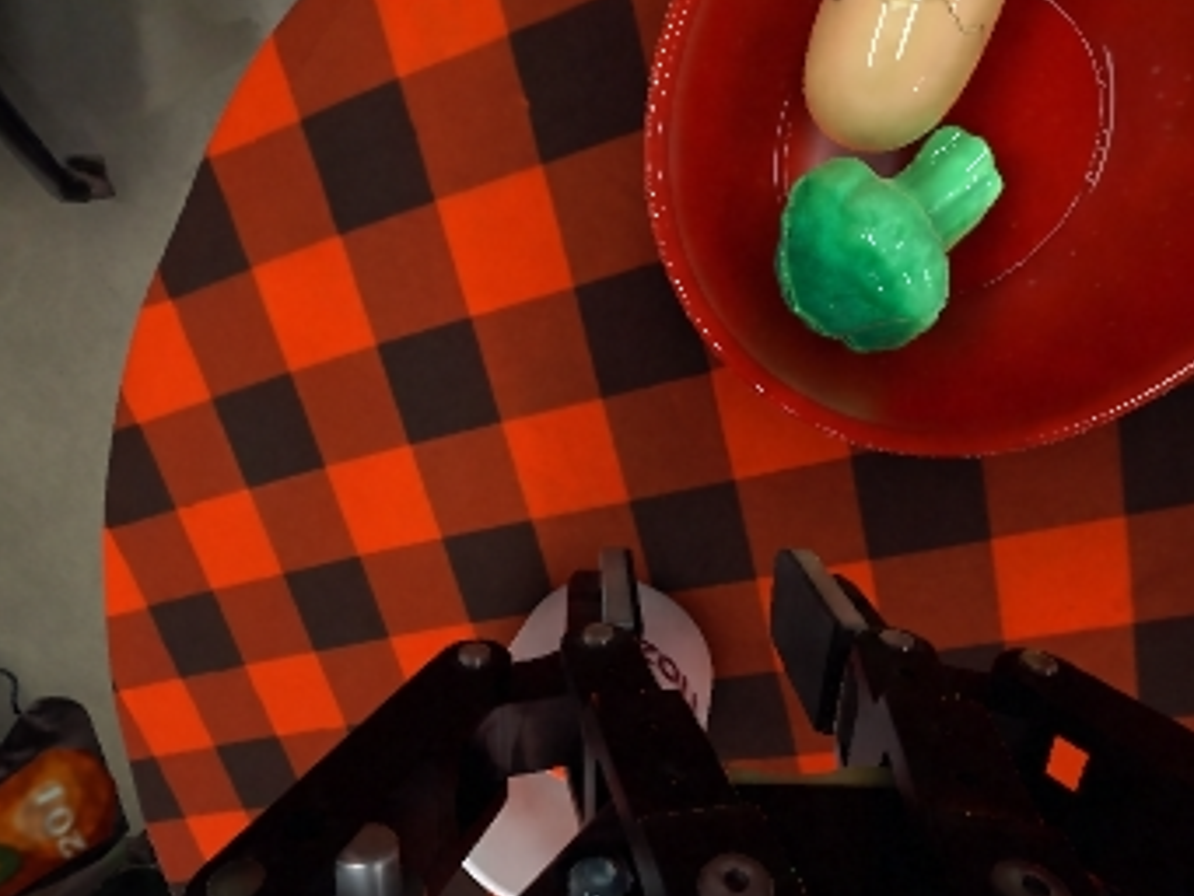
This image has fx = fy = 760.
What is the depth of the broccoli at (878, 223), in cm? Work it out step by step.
True size ≈ 4.4 cm
Endpoints: (798, 184), (945, 255)
Size in the image = √((945 − 798)² + (255 − 184)²) = 163 px
Distance from the camera = focal length × true size ÷ size in the image = 760 × 4.4 ÷ 163 = 20.5 cm
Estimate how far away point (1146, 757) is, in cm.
9.6
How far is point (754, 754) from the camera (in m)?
0.320
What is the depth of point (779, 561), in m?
0.162
